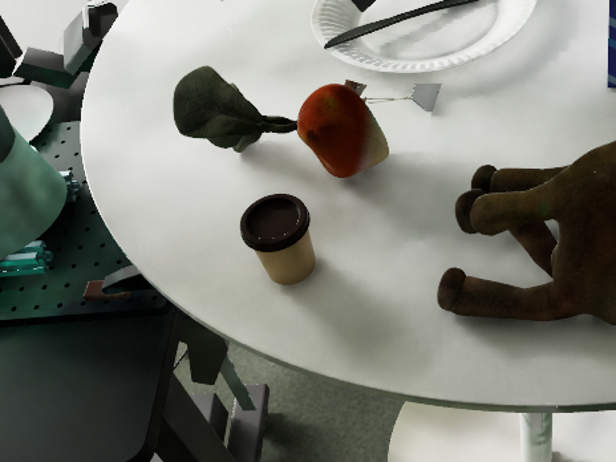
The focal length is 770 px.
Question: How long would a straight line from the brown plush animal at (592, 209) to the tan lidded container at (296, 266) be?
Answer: 21.8 centimeters

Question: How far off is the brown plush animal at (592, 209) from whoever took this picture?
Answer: 45.3 centimeters

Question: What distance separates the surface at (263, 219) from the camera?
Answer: 56.8 centimeters

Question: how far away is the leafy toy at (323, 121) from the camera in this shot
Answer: 59.7 centimeters

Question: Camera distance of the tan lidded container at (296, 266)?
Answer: 57.2 centimeters

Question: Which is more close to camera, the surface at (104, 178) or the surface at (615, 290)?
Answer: The surface at (615, 290)

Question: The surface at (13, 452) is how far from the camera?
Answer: 70.4 centimeters

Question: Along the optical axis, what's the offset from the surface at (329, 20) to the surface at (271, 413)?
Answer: 96.9 centimeters

